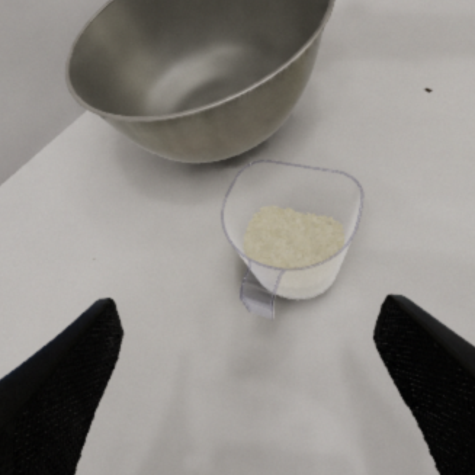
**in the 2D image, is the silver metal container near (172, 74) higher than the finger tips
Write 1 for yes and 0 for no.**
1.

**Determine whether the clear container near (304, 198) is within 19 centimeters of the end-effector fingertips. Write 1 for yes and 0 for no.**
1

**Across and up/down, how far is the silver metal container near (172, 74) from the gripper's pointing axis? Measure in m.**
Left by 0.078 meters / up by 0.083 meters.

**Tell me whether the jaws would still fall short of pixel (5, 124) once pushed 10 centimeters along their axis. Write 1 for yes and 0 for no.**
1

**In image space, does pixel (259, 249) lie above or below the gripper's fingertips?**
Above.

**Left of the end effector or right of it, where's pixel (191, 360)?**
Left.

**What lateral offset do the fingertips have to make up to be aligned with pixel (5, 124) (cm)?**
Left by 26.0 centimeters.

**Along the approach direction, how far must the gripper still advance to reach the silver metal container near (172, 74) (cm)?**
Around 29.3 centimeters.

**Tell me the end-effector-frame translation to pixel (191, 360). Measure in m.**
Left by 0.037 meters / down by 0.093 meters / forward by 0.049 meters.

